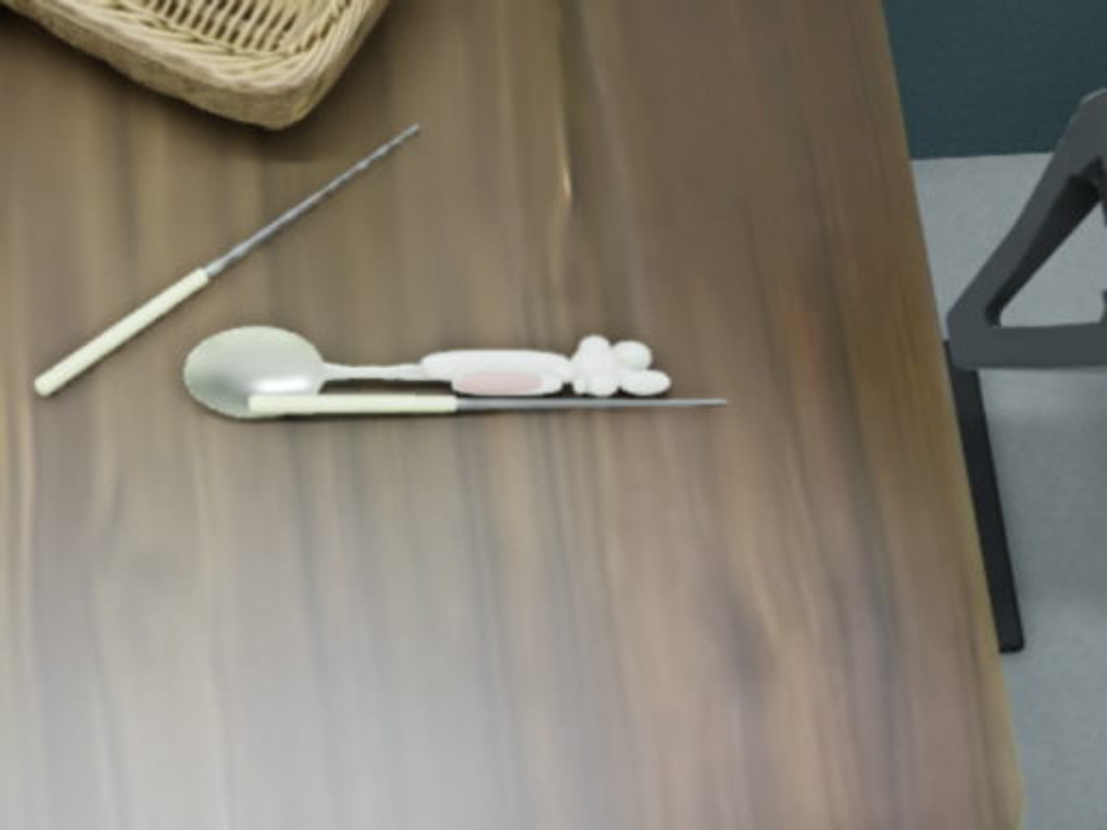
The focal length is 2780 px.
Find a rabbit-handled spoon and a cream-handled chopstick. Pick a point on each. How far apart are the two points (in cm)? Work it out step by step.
Rabbit-handled spoon: pixel (217, 377), depth ~ 106.9 cm
Cream-handled chopstick: pixel (312, 405), depth ~ 106.6 cm
Difference across the image ~ 3.8 cm
Depth difference = 106.9 - 106.6 = 0.3 cm
Distance = sqrt(difference across the image**2 + depth difference**2) = sqrt(3.8**2 + 0.3**2) = 3.8 cm
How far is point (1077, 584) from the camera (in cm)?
167.2
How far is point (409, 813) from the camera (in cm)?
102.7
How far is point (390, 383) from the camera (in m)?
1.08
